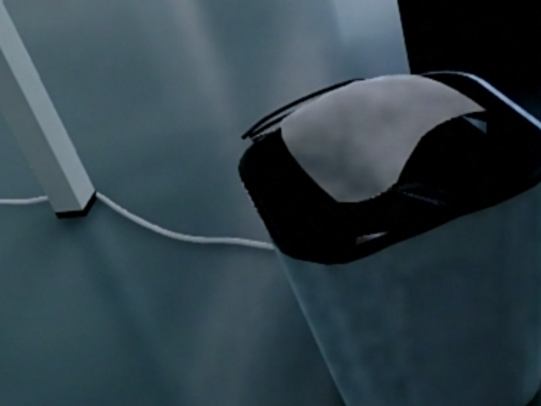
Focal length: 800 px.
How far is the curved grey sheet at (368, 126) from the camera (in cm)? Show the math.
Physical size ≈ 13.5 cm
Edges: (310, 174), (428, 78)
Size in pixels = √((428 - 310)² + (174 - 78)²) = 152 px
Distance = focal length × physical size / size in pixels = 800 × 13.5 / 152 = 71.1 cm
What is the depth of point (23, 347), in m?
1.012
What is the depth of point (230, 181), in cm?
117.3
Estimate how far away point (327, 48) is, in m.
1.423
